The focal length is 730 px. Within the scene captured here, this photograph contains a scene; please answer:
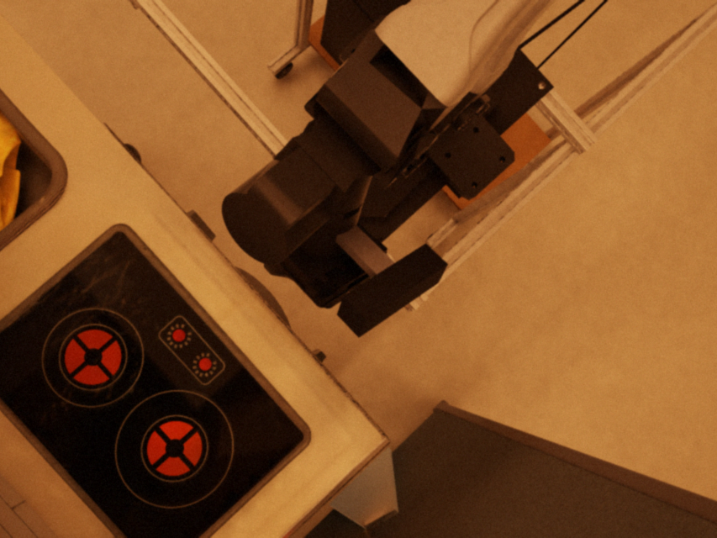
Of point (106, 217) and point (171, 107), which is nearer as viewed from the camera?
point (106, 217)

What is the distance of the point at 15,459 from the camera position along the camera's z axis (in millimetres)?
667

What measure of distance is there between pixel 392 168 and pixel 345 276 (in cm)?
13.0

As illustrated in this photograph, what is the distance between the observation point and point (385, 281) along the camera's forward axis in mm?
548

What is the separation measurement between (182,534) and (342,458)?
6.38 inches

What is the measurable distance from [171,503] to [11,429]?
161 mm

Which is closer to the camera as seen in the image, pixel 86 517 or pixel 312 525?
pixel 86 517

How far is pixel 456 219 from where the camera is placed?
4.496ft

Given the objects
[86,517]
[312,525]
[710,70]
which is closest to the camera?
[86,517]

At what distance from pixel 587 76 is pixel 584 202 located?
264 millimetres

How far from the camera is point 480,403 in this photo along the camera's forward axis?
141.3 centimetres

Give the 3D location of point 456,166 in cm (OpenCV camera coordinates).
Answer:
(9.8, -10.3, 73.6)

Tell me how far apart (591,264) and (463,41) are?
1.122 meters

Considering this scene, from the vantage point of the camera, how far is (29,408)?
0.668m

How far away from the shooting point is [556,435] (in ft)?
4.674

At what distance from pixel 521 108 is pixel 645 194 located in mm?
820

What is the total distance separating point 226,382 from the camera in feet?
2.269

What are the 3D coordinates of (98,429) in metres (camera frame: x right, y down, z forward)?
(-0.240, 0.149, 0.674)

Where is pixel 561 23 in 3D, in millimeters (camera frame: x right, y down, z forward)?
(420, -508, 1510)

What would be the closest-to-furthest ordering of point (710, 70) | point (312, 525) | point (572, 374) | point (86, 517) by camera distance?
1. point (86, 517)
2. point (312, 525)
3. point (572, 374)
4. point (710, 70)

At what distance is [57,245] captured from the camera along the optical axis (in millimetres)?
689

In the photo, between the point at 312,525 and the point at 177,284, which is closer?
the point at 177,284

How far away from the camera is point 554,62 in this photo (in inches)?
59.05
